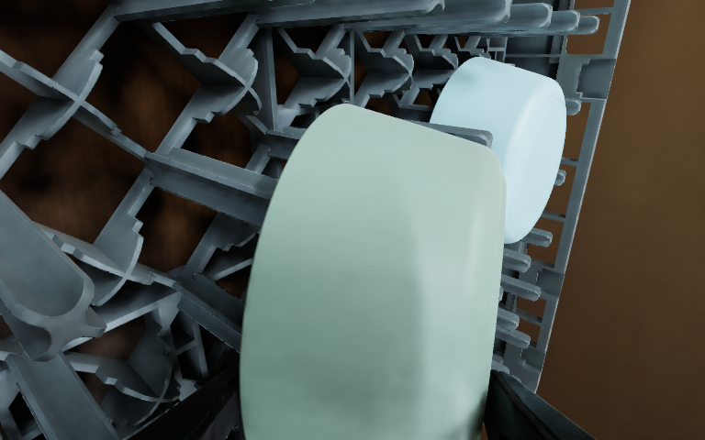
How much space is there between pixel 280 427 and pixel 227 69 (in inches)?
4.35

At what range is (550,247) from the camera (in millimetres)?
452

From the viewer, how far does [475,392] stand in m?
0.08

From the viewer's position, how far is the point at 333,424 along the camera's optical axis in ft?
0.27

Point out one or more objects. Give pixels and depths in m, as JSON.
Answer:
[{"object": "green bowl", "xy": [367, 324], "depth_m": 0.077}]

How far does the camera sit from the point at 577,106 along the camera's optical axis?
0.28m

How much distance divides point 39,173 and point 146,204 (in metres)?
0.04

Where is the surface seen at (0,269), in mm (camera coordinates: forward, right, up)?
(65, -58, -8)

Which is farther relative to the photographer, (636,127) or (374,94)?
(636,127)

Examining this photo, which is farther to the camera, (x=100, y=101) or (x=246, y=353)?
(x=100, y=101)

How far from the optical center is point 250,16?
0.16 m

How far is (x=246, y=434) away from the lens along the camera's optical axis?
0.276 ft

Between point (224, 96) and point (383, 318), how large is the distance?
10.4 centimetres

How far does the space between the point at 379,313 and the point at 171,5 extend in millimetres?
90

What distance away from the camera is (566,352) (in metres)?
0.47

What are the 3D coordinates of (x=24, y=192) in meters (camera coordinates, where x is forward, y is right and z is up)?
(0.128, -0.106, 0.009)

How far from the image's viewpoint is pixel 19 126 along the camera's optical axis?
0.11 meters

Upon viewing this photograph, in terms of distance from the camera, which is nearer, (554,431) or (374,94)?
(554,431)
